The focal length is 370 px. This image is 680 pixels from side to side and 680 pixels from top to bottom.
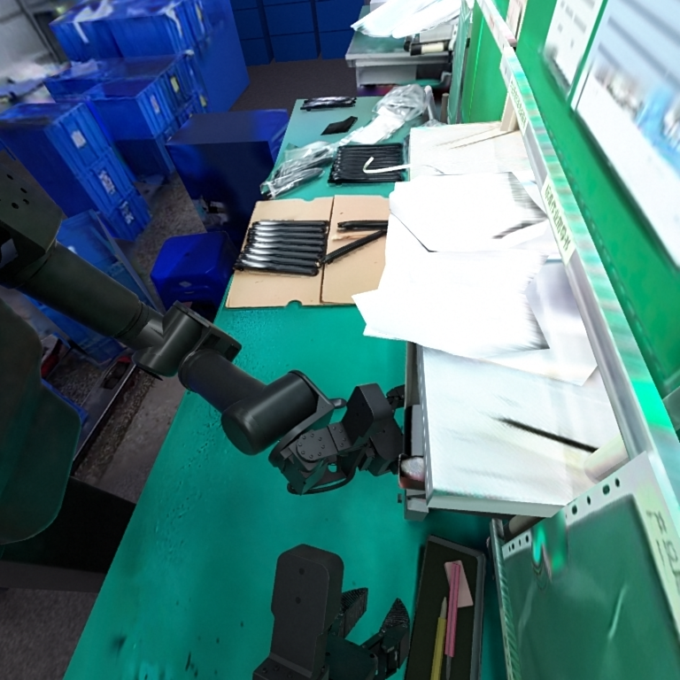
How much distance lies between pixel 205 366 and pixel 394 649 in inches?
17.12

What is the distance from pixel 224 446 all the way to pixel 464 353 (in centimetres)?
54.9

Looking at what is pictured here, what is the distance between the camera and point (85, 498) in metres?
0.708

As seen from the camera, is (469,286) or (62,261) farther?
(62,261)

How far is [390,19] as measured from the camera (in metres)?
1.050

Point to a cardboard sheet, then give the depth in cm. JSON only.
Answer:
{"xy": [259, 289], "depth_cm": 97.7}

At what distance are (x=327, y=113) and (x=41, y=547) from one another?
171.8 centimetres

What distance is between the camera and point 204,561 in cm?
60.8

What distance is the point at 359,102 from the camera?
163.4 centimetres

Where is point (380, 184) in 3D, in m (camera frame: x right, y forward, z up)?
(0.135, 1.224, 0.520)

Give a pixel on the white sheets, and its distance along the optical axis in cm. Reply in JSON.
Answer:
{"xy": [476, 320], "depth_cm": 37.2}

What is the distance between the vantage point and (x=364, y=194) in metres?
1.199

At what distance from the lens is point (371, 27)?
1.020 m

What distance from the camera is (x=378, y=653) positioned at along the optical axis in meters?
0.350

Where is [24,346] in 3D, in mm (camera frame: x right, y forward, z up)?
(-358, 414, -8)

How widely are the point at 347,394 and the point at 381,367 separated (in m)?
0.096

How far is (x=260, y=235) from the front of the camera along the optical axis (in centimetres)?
109.4

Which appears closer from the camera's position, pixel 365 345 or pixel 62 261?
pixel 62 261

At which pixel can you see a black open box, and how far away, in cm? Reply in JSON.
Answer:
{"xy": [433, 589], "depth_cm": 55.1}

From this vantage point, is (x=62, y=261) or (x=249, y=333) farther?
(x=249, y=333)
